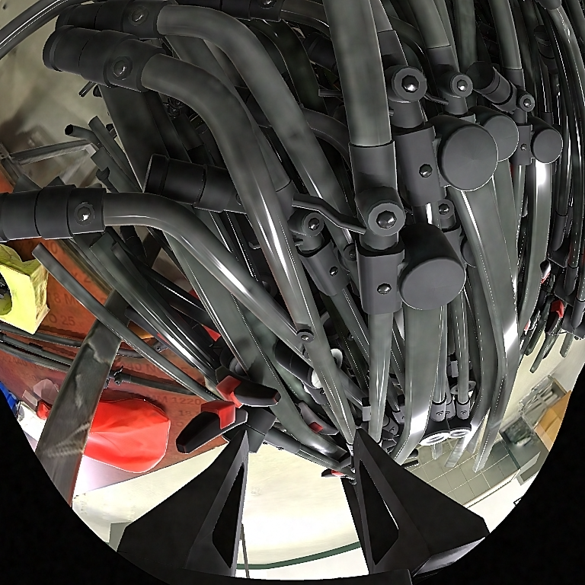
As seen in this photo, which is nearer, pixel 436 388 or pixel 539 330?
pixel 436 388

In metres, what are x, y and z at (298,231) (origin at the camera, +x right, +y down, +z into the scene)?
(0.004, -0.042, 0.193)

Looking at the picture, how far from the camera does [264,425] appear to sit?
0.327 metres

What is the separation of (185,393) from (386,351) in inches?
23.39

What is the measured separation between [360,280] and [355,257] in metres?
0.025

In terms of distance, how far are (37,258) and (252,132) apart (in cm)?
27.2

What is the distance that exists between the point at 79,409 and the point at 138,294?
13.7cm

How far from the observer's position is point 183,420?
0.742 m

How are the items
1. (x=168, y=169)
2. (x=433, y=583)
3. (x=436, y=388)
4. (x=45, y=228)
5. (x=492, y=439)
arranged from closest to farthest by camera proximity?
(x=433, y=583)
(x=45, y=228)
(x=168, y=169)
(x=436, y=388)
(x=492, y=439)

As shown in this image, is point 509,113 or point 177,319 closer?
point 509,113

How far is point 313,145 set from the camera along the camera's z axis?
142 millimetres

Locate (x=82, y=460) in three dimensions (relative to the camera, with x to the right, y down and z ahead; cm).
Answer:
(-86.4, 69.2, 82.2)

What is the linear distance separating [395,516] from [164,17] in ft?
0.757

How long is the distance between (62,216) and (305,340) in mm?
165

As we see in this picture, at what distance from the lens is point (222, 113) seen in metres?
0.105

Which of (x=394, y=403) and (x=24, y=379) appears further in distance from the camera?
(x=24, y=379)

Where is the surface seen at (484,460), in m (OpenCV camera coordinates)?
(0.416, 0.363, 0.451)

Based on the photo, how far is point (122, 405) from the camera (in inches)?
24.24

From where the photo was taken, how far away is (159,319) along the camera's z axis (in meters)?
0.303

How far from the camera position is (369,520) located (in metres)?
0.088

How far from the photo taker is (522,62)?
20.1cm

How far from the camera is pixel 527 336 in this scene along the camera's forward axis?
0.589 m

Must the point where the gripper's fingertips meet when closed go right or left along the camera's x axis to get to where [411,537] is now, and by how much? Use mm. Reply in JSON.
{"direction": "right", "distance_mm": 28}

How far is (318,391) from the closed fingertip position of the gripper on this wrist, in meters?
0.220

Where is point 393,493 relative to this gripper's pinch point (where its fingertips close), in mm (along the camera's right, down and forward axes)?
(27, -7, -52)

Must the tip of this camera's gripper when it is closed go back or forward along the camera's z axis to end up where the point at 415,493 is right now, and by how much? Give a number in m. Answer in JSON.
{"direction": "back", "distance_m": 0.055}

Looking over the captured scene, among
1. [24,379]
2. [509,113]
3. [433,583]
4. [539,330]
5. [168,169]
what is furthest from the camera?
[24,379]
